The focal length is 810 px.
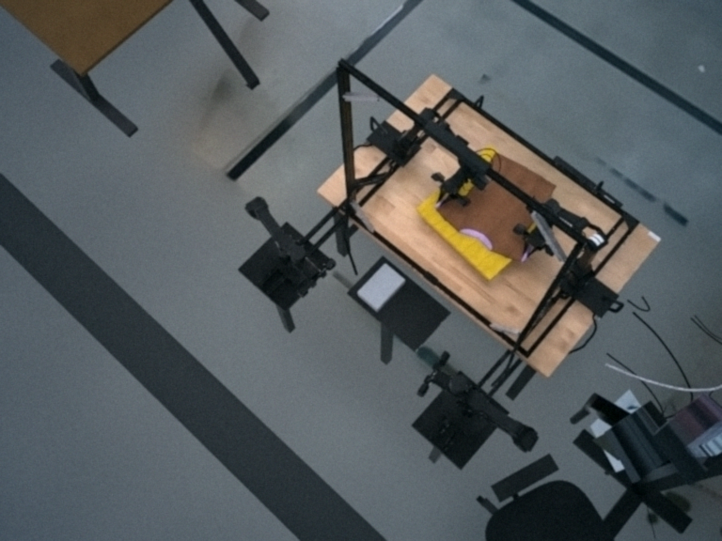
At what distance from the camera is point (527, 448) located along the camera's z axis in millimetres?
2902

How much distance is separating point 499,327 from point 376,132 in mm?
1014

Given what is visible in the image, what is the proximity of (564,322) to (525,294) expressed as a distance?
18.8 centimetres

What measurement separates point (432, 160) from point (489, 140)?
10.44 inches

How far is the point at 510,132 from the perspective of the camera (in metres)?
3.508

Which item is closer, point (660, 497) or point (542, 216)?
point (542, 216)

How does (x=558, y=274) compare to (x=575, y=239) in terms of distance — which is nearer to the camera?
(x=575, y=239)

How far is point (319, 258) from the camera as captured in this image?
3.341 metres

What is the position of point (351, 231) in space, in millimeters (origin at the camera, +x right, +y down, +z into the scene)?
(-49, -193, 3996)

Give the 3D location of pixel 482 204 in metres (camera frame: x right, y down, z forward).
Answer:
(0.496, -0.270, 3.294)

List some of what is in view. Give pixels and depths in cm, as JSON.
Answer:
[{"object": "board", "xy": [478, 250], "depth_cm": 323.0}, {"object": "box", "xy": [382, 280], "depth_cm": 327.2}]

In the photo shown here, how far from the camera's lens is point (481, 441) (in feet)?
10.073

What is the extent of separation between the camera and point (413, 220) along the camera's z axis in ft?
11.136

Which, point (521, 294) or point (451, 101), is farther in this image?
point (451, 101)

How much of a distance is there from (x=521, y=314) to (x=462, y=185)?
0.568 meters

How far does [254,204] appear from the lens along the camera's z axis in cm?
324.3

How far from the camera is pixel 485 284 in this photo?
329.0 cm

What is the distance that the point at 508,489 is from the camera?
120.35 inches
